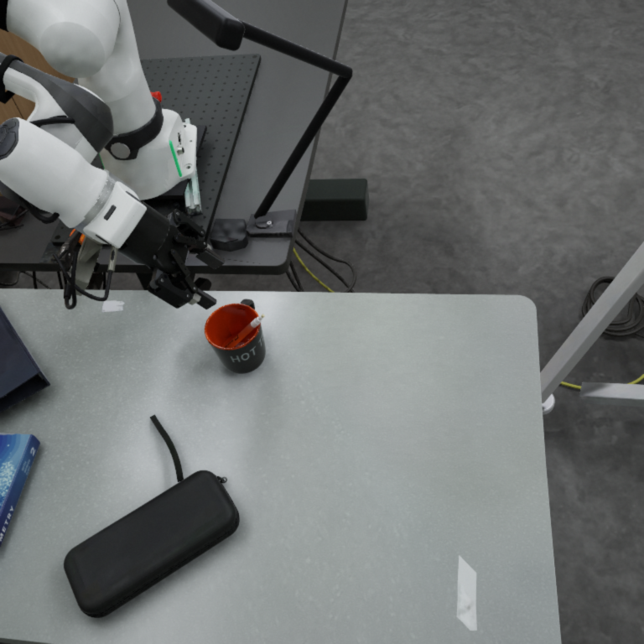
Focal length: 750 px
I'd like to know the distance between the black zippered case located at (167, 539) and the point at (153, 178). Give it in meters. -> ~0.68 metres
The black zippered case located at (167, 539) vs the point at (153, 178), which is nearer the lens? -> the black zippered case located at (167, 539)
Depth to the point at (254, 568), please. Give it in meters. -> ~1.01 metres
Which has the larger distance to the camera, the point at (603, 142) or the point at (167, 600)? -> the point at (603, 142)
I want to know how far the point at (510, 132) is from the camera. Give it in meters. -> ~2.57 metres
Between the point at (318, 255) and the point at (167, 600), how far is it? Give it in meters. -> ~1.48 metres
